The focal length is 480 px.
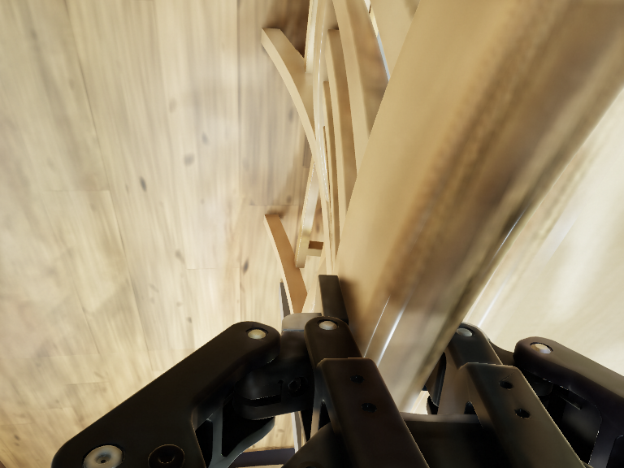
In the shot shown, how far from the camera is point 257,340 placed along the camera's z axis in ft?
0.375

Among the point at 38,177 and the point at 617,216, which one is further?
the point at 38,177

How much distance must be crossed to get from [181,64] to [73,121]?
10.46 inches

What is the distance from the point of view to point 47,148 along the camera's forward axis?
3.382 feet

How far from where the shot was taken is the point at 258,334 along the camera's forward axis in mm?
117

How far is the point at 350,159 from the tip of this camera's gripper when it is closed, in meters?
0.100

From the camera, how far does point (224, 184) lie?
3.795 feet

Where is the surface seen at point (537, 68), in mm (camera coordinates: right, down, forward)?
(33, -24, 70)

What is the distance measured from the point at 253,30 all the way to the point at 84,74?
344mm

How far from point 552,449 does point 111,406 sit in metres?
1.961

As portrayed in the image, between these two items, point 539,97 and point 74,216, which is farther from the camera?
point 74,216

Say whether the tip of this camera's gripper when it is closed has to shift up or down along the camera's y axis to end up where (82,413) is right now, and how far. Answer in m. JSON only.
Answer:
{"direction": "down", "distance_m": 0.648}

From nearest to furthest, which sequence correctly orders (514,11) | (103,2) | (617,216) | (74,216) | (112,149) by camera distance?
1. (514,11)
2. (617,216)
3. (103,2)
4. (112,149)
5. (74,216)

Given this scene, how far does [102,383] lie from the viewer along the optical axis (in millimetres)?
1663

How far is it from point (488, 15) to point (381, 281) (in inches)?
2.19

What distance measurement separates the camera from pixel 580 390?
111 mm

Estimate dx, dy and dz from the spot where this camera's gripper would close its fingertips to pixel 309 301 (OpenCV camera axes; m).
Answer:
(-0.022, 0.070, 0.502)

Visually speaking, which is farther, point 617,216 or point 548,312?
point 548,312

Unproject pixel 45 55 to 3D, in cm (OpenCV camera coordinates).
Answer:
(-50.6, -33.8, 90.1)

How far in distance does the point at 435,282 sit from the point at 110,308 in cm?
146.0

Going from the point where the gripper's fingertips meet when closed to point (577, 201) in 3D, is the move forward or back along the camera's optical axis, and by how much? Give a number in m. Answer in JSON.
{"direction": "forward", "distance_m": 0.074}

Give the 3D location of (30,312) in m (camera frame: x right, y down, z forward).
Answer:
(-0.812, 0.226, 1.371)

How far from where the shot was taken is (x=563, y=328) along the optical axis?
1.081ft

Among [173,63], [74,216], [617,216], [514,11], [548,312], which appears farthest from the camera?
[74,216]

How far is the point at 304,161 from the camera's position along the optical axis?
1143 mm

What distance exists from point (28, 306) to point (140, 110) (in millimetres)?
734

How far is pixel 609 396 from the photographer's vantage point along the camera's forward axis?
0.106 meters
